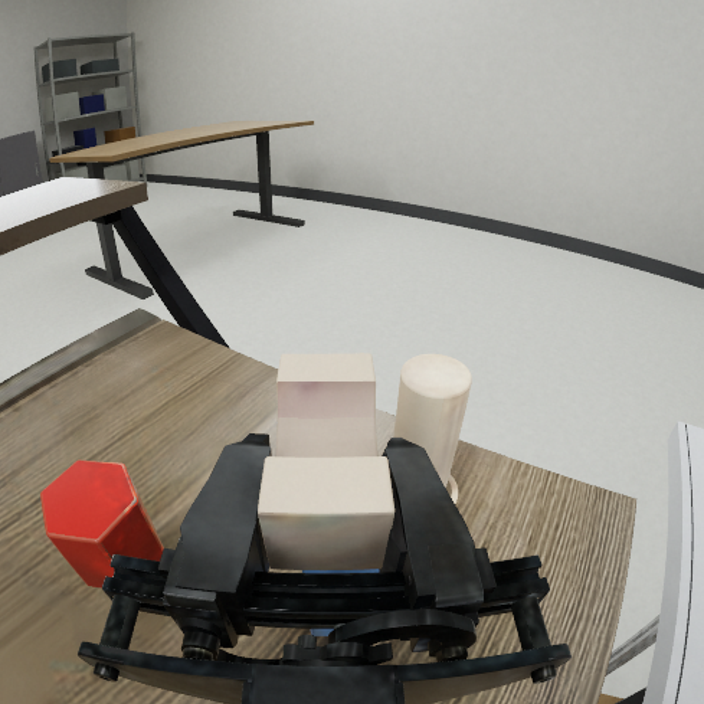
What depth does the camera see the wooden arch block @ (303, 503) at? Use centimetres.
9.0 cm
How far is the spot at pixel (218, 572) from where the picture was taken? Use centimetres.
7.8 cm
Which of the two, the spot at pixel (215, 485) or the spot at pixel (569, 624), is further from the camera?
the spot at pixel (569, 624)
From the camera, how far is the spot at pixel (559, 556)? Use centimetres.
19.3 cm
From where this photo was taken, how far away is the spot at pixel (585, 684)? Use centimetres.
13.4 cm
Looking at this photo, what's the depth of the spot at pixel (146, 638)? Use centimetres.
15.2 cm
